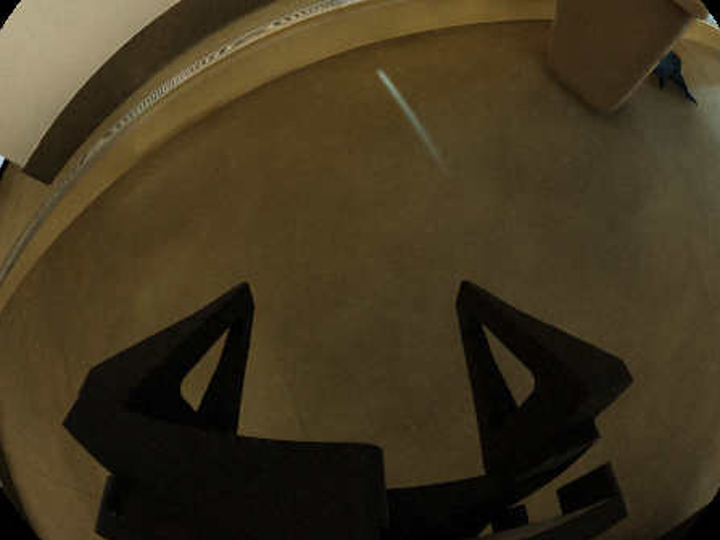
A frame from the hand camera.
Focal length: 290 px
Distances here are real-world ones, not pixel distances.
How far off is the spot at pixel column 263, row 400 from the spot at pixel column 619, row 281?
Answer: 0.451 m
Could you check if the spot at pixel column 305, row 253 is closer to the camera than 0.51 m? Yes or no?
Answer: yes
Report the point-to-point distance between the spot at pixel column 99, row 168 and the spot at pixel column 305, row 253.
Answer: 0.516 m
Is the spot at pixel column 99, row 168 nearer to the point the photo was taken from than the spot at pixel column 430, row 102? Yes or no?
Answer: no
please estimate depth for the spot at pixel column 648, row 376
Answer: 0.223 m
I want to know how far the spot at pixel column 337, row 355 is from the camera.
Answer: 0.309 m
